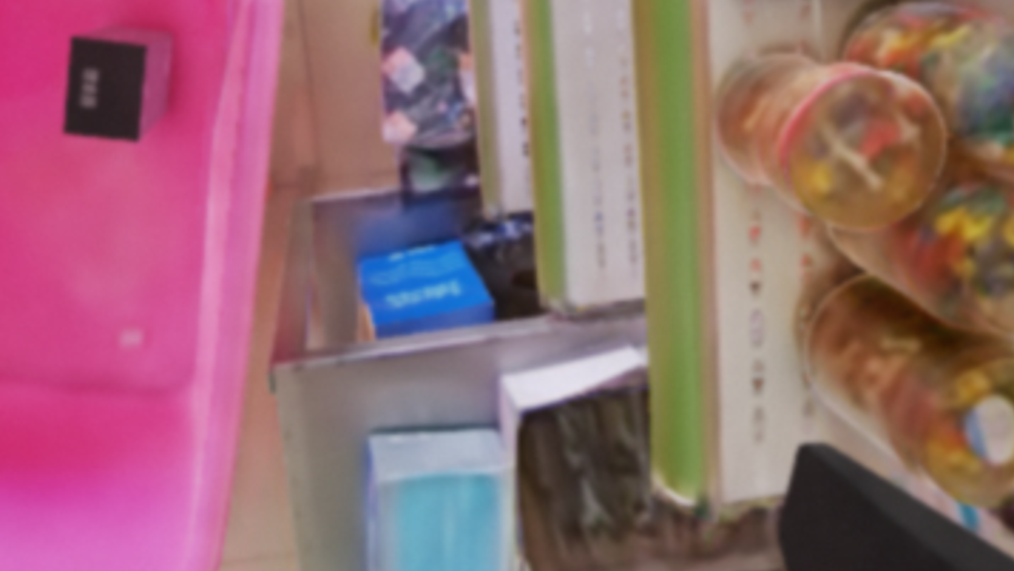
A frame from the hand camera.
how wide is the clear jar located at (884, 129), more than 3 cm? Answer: yes
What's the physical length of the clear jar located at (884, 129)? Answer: 9.3 cm
